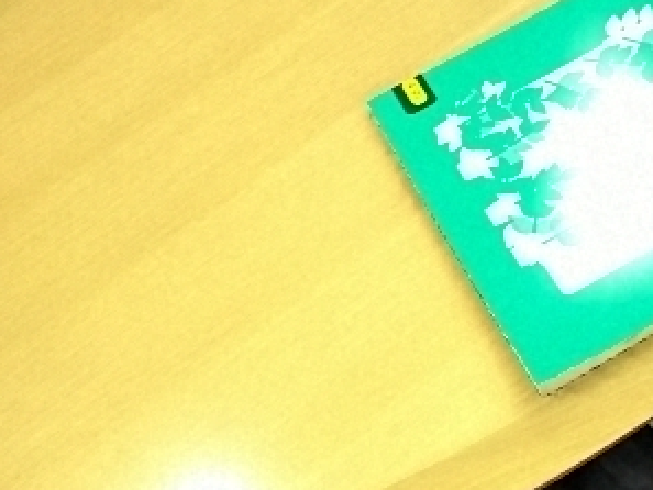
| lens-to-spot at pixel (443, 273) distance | 0.40 m. |
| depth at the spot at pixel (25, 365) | 0.45 m. |
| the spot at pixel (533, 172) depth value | 0.40 m. |
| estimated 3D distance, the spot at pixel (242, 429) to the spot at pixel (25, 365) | 0.13 m. |
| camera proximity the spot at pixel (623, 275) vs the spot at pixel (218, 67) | The spot at pixel (623, 275). |
